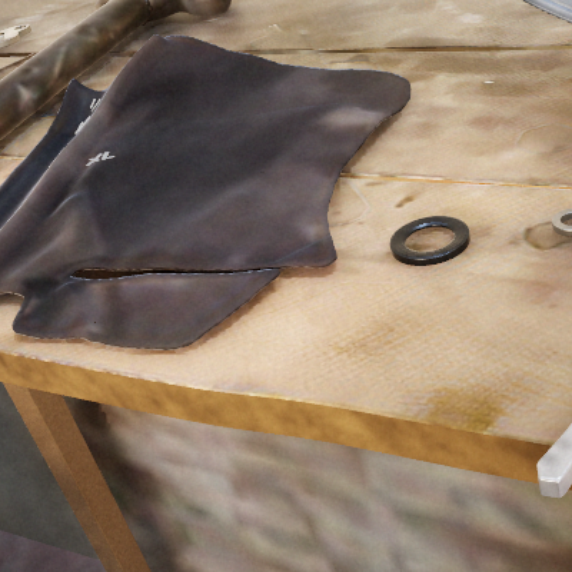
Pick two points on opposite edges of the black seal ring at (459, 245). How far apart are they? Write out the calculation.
True span ≈ 3.0 cm
Edge pixels: (390, 248), (470, 232)
Span in the image = √((470 - 390)² + (248 - 232)²) = 82 px
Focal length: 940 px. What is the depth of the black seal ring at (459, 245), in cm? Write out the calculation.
Depth = focal length · true span / span in the image = 940 · 3.0 / 82 = 34.4 cm
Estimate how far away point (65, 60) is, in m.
0.578
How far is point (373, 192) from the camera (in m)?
0.398
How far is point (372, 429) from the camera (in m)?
0.287
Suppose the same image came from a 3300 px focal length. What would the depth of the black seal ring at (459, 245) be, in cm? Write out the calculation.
Depth = focal length · true span / span in the image = 3300 · 3.0 / 82 = 120.7 cm
